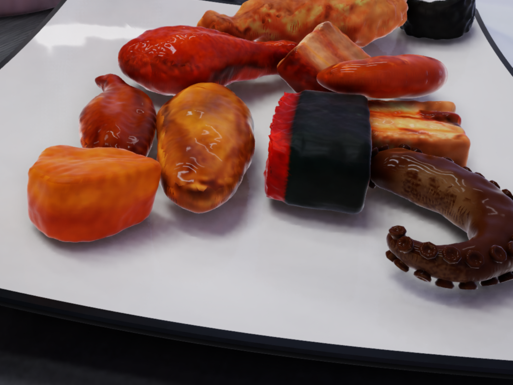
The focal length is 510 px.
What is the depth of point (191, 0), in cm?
28.6
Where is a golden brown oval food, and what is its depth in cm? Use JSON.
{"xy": [191, 168], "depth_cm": 13.8}
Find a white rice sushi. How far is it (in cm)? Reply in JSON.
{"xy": [449, 6], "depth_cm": 23.6}
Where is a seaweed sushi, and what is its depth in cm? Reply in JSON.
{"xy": [310, 122], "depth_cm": 15.1}
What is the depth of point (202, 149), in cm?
14.6
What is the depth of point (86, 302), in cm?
11.0
